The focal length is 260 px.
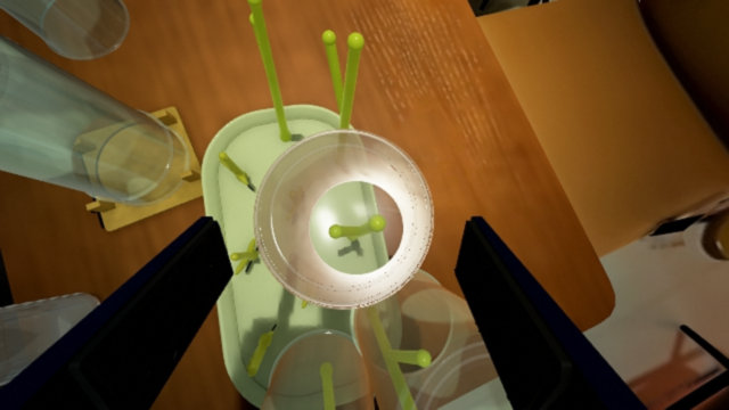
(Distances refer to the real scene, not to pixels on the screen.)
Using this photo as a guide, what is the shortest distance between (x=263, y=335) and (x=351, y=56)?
0.24m

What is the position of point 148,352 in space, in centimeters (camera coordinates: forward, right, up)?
(6.1, -5.1, -3.5)

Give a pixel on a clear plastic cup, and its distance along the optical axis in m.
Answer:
(335, 227), 0.100 m

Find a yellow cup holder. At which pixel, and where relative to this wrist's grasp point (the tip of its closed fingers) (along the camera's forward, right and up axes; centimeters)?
(109, 216), offset (17.5, -25.9, 0.4)

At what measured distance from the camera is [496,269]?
2.75 inches

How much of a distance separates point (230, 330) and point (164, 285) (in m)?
0.22

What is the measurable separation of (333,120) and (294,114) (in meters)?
0.04

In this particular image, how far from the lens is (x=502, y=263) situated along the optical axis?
2.78 inches

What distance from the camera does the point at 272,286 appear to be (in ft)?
0.84

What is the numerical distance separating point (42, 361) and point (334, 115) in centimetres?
26.6

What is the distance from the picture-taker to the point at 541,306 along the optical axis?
2.25 inches

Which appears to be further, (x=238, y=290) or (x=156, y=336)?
(x=238, y=290)

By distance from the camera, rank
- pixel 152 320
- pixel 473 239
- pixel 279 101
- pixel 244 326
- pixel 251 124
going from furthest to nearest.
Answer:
pixel 251 124 > pixel 244 326 > pixel 279 101 > pixel 473 239 > pixel 152 320

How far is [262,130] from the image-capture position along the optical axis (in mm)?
281

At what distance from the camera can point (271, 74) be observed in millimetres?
177

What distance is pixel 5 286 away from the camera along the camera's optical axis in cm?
47.9

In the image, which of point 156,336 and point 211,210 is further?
point 211,210

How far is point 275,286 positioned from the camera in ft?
0.84

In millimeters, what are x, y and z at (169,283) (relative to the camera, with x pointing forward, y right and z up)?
(68, -51, -20)
